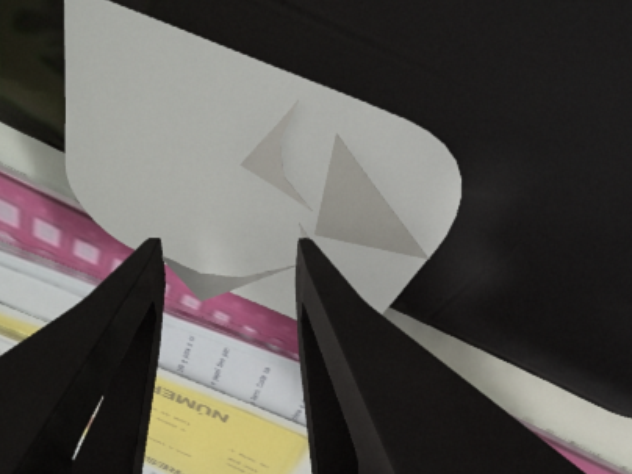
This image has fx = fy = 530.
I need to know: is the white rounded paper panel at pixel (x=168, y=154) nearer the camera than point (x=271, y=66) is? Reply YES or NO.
NO
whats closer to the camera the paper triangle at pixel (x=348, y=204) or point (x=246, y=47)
Point (x=246, y=47)
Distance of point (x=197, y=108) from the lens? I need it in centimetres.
13.0 cm
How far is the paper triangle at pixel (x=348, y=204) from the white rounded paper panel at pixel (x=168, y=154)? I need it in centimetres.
5.1 cm
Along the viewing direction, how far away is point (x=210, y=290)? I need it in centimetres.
12.8 cm
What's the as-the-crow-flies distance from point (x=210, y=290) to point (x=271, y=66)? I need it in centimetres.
5.5 cm
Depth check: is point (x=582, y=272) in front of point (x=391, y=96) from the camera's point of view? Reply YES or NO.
NO
